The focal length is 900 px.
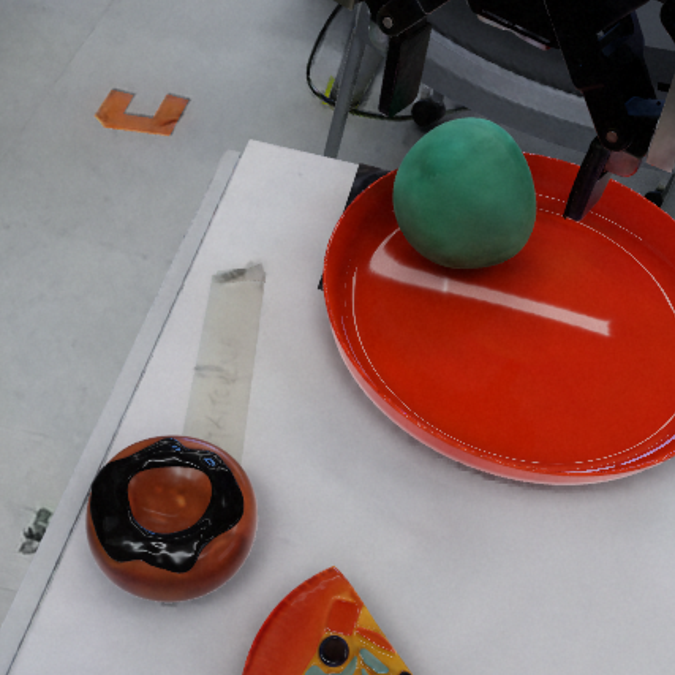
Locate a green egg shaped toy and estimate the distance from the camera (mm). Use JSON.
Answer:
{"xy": [460, 196], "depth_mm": 378}

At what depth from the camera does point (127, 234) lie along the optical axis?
153.2cm

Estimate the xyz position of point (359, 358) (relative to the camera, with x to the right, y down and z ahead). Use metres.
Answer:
(0.009, 0.009, 0.382)

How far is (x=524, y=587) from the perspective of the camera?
0.329 m

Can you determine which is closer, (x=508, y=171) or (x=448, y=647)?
(x=448, y=647)

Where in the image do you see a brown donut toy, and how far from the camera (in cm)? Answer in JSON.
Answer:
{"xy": [192, 517], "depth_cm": 30.6}

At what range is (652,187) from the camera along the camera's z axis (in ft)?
5.768

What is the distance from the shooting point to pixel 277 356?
382mm

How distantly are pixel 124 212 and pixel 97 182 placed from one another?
91mm

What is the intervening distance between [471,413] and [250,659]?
5.48 inches

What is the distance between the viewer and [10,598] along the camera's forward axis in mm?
1123

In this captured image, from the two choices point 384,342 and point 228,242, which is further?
point 228,242

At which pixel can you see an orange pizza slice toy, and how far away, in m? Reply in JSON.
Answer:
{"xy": [313, 661], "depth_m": 0.287}

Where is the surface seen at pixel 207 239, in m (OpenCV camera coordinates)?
(-0.061, -0.046, 0.420)

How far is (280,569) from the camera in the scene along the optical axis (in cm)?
32.3

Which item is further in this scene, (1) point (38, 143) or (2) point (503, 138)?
(1) point (38, 143)

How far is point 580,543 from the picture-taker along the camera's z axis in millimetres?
343

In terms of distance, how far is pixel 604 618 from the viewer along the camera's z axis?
0.325 meters

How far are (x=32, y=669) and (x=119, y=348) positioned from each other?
1.121 meters

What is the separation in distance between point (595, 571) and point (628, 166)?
0.150 metres
